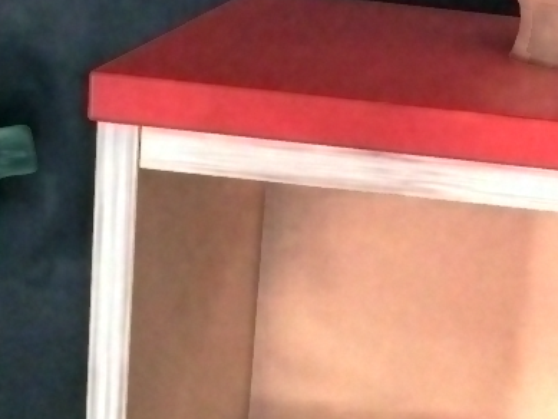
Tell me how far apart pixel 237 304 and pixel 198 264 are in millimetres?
36

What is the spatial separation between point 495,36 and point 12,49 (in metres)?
0.100

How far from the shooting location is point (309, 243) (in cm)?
23.6

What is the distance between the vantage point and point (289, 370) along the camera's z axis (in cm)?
24.5

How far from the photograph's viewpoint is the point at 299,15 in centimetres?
19.9

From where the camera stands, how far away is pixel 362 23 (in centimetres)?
19.6

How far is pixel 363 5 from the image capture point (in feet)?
0.714

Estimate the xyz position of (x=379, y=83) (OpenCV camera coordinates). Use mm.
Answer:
(13, -16, 149)

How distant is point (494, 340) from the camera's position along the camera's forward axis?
234 millimetres

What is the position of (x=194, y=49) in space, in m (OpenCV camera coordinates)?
(-0.011, -0.021, 0.162)

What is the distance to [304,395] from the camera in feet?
0.805

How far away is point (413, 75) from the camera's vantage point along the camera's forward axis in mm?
156

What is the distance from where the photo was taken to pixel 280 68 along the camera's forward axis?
0.154 meters

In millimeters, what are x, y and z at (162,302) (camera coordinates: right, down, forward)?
(-15, 12, 169)
